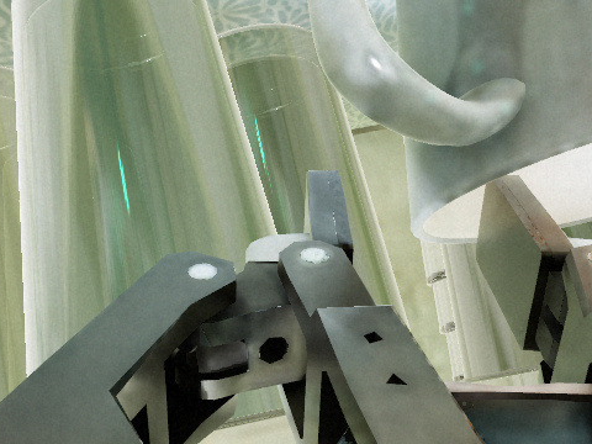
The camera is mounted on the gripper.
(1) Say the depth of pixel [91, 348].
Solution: 10.2 centimeters.
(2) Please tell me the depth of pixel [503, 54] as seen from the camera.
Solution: 15.0 centimeters.
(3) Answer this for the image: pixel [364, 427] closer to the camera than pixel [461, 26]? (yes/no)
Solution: Yes.
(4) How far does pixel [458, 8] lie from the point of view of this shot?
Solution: 16.1 centimeters.
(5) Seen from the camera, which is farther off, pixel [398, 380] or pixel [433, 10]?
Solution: Pixel [433, 10].
